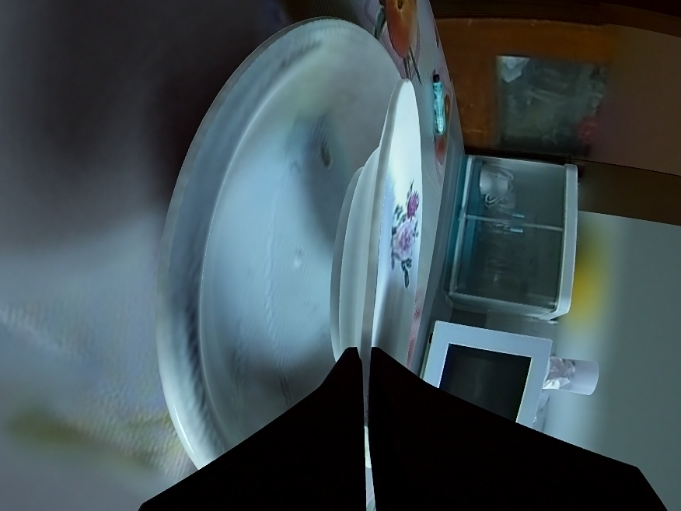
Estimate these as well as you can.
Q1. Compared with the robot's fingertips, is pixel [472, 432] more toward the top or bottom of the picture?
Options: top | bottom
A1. bottom

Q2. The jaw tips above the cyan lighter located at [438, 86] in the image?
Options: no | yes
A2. no

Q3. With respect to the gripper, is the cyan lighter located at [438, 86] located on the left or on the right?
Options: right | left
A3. right

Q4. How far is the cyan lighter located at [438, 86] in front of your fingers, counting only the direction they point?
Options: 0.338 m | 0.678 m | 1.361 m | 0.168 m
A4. 0.338 m

